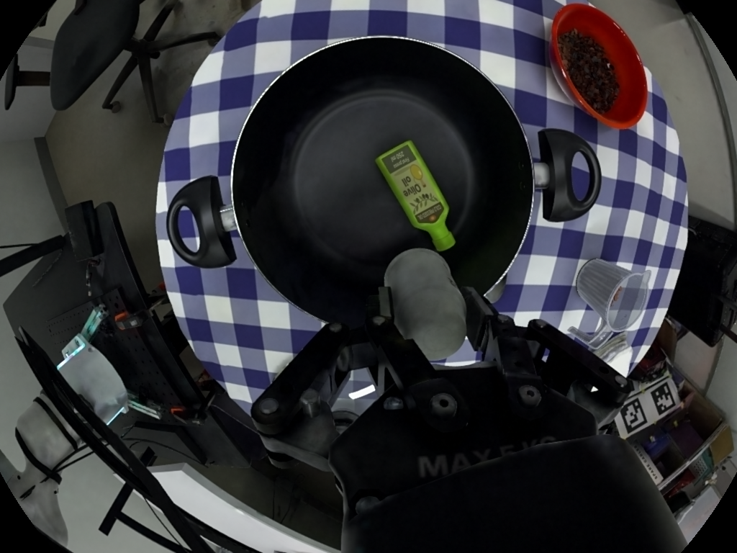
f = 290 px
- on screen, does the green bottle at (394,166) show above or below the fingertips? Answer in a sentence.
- In the frame, the green bottle at (394,166) is above the fingertips.
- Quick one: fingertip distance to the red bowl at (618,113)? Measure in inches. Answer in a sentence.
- Measured from the fingertips, the red bowl at (618,113) is 14.4 inches away.
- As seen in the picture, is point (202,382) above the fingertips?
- No.
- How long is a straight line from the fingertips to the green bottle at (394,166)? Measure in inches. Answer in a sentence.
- Right now, the green bottle is 6.1 inches from the gripper tips.
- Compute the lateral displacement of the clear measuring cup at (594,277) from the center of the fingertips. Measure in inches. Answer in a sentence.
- Seen from the wrist camera, the clear measuring cup at (594,277) is offset from the fingertips by 10.2 inches to the right.
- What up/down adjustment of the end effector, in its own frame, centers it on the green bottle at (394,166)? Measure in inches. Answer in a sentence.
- The gripper's vertical error to the green bottle at (394,166), expressed in its own frame, is 3.0 inches up.
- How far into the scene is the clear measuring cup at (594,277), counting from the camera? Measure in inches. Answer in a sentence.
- Along the camera's viewing axis, the clear measuring cup at (594,277) is 11.6 inches out.
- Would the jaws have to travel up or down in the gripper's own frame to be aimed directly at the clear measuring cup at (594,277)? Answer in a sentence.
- In gripper coordinates, pointing straight at the clear measuring cup at (594,277) requires the gripper to move down.
